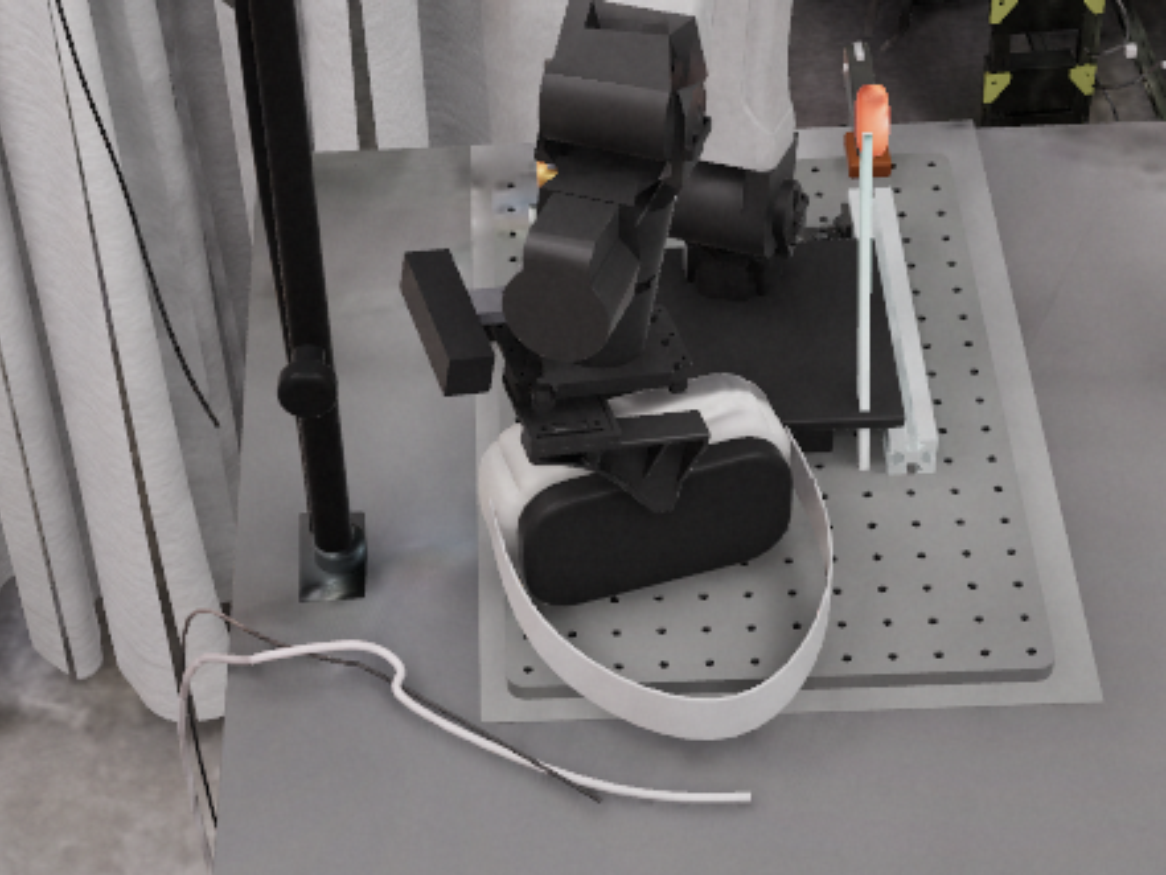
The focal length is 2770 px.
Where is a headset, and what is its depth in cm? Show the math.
Pixel: (744, 511)
Edges: (513, 610), (829, 525)
Apparent span = sqrt((829 - 513)^2 + (610 - 525)^2) = 327 px
Physical span ≈ 18.9 cm
Distance = focal length * physical span / apparent span = 2770 * 18.9 / 327 = 160.1 cm
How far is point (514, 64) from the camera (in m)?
2.329
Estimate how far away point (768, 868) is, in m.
1.467
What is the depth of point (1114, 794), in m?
1.481
